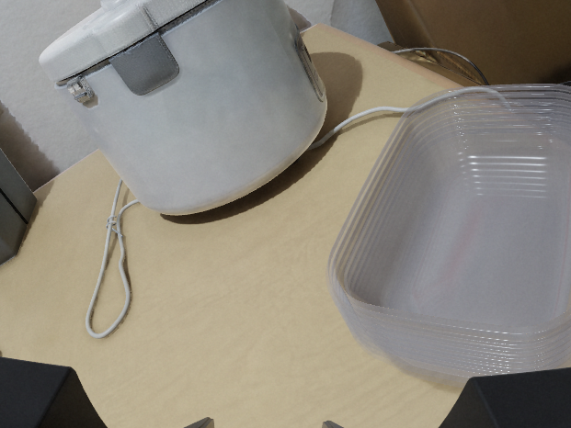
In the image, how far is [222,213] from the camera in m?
0.504

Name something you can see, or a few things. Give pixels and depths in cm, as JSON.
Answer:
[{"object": "clear plastic container", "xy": [482, 153], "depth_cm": 33.5}, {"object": "power cord", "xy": [112, 213], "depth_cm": 58.4}, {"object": "white rice cooker", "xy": [188, 99], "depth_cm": 39.7}]

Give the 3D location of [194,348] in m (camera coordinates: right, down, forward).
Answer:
(-0.075, 0.112, 0.373)

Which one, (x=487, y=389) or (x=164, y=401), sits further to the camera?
(x=164, y=401)

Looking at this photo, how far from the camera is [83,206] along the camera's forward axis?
27.10 inches

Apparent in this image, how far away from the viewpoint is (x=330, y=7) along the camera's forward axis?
0.885 metres

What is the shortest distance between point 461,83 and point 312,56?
24.4 cm

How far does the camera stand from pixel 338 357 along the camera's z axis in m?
0.312

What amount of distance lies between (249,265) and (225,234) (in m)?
0.064

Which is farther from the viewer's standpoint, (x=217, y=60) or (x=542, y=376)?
(x=217, y=60)

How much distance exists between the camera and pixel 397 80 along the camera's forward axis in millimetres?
564

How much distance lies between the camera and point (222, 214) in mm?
502

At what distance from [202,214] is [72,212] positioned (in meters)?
0.298

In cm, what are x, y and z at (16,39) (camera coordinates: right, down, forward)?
(-49.5, -32.7, 72.7)

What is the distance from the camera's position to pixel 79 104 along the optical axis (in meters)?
0.415

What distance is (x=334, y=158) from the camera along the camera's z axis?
1.618 feet

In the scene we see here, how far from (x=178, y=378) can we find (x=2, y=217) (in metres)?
0.507

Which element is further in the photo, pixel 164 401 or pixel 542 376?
pixel 164 401
